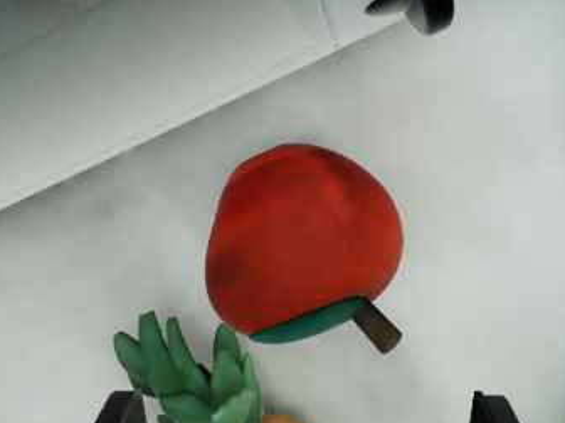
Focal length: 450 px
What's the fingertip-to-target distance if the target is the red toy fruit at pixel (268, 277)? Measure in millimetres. Roughly 37 mm
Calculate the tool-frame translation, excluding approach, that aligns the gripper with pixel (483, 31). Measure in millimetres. 79 mm right and 97 mm up
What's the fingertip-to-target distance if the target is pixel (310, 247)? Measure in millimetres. Roughly 43 mm
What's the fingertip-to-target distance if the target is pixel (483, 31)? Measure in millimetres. Roughly 170 mm
